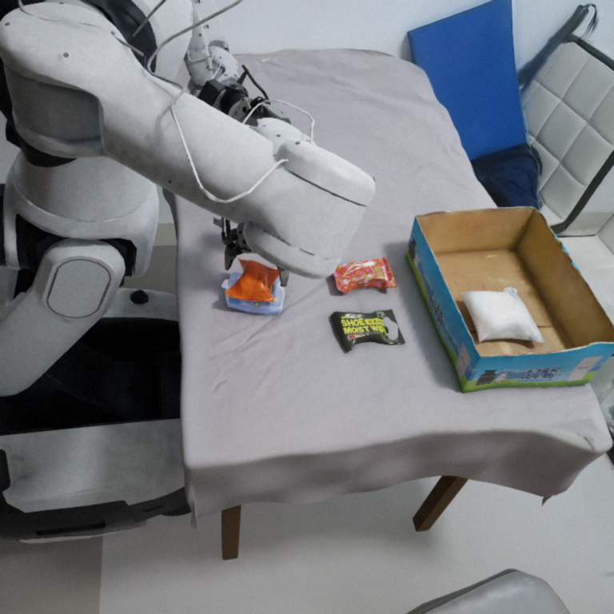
From where the picture was taken, the red floral wipes pack @ (384, 277) is about 1.10 meters away.
From where the picture was taken, the black wipes pack @ (353, 327) is about 1.03 meters away.
From where the picture was taken, the orange snack bag @ (249, 286) is about 1.01 meters away.
